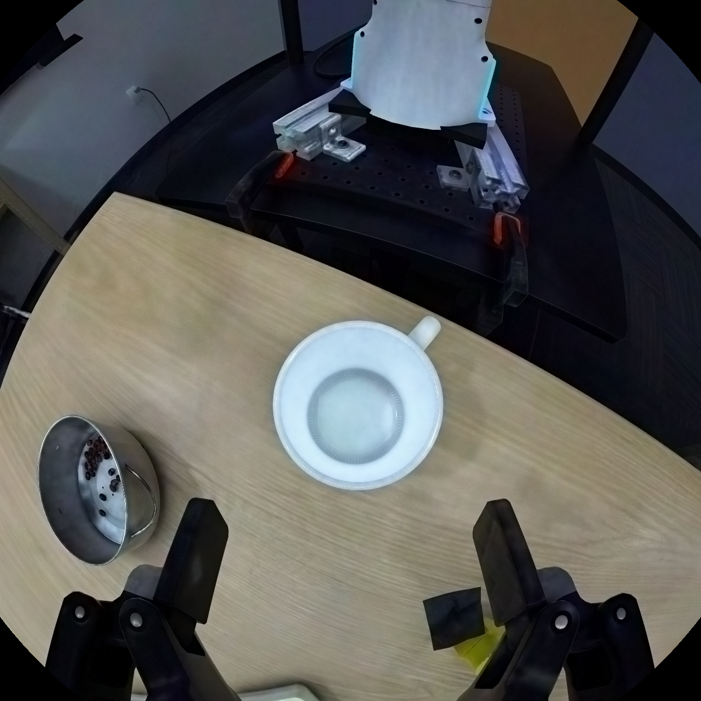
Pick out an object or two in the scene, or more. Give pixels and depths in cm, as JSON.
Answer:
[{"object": "silver metal container", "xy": [132, 464], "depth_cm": 17.2}, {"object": "white mug", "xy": [362, 430], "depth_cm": 21.2}]

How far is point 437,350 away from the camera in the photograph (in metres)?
0.23

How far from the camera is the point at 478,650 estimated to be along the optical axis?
0.12 meters

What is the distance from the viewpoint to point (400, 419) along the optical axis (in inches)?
8.31

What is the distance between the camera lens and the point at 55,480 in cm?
16.2

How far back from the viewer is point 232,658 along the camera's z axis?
0.500ft

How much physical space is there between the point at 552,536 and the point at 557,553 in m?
0.02

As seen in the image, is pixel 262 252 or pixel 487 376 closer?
pixel 487 376

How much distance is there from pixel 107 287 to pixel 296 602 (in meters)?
0.36

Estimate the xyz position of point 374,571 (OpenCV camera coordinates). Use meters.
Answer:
(0.018, 0.165, 0.185)

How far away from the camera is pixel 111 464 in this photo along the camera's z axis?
0.662 ft

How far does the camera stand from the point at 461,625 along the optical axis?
0.16m

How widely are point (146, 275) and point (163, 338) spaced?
8.1 cm

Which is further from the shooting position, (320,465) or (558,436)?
(558,436)

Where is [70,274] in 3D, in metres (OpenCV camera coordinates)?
(-0.358, -0.097, 0.263)

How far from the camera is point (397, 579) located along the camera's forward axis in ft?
0.60

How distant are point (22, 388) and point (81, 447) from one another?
0.17 metres
